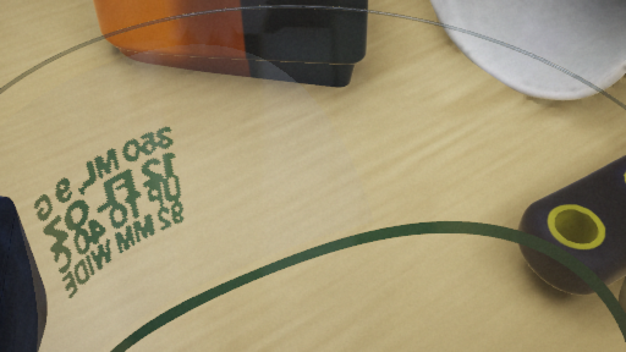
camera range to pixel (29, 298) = 4 inches
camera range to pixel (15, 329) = 3 inches
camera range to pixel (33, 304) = 4 inches
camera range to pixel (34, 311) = 4 inches
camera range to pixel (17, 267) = 4 inches
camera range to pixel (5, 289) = 3 inches
